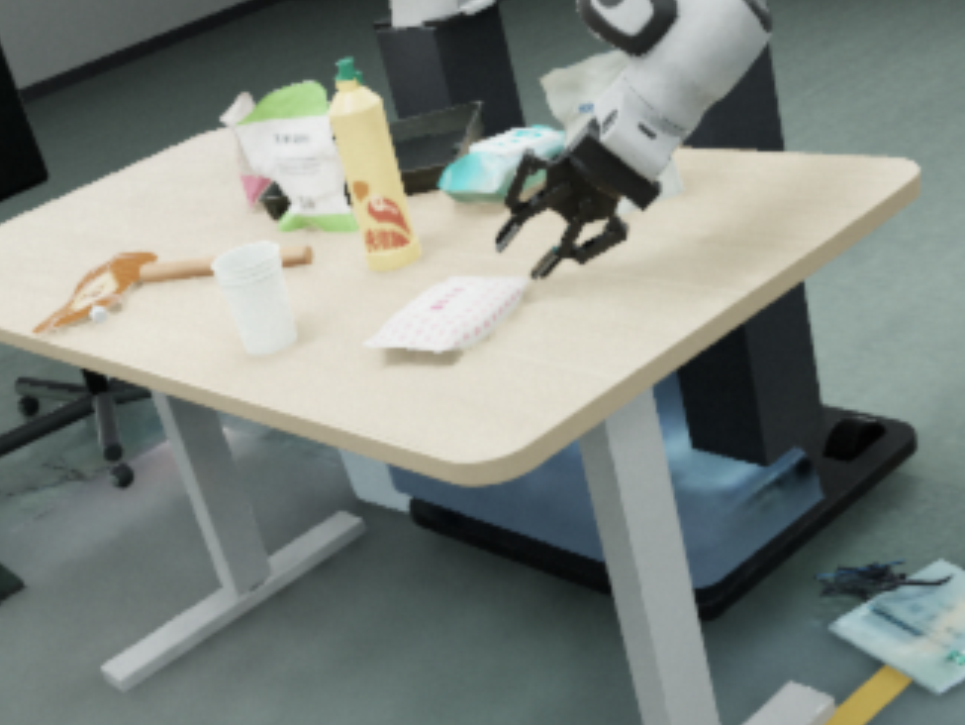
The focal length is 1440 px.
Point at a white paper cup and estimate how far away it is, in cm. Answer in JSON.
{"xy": [259, 289], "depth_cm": 149.0}
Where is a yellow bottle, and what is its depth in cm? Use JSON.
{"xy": [396, 230], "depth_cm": 164.2}
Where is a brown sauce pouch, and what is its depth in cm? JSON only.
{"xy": [111, 286], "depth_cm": 183.1}
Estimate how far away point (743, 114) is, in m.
1.890
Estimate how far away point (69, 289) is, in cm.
191.4
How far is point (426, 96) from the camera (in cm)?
225.6
